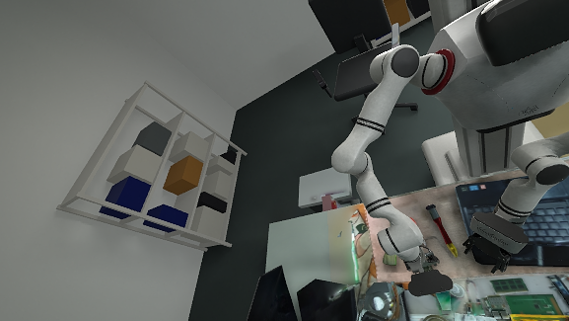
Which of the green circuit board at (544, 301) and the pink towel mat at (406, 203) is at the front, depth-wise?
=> green circuit board
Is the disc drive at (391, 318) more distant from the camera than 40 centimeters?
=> Yes.
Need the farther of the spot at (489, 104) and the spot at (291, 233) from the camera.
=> spot at (291, 233)
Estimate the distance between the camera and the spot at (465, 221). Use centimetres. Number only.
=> 72.2
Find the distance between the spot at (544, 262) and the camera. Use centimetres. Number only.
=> 58.7
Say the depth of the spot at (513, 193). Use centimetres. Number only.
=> 50.9
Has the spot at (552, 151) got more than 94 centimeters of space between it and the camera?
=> No.
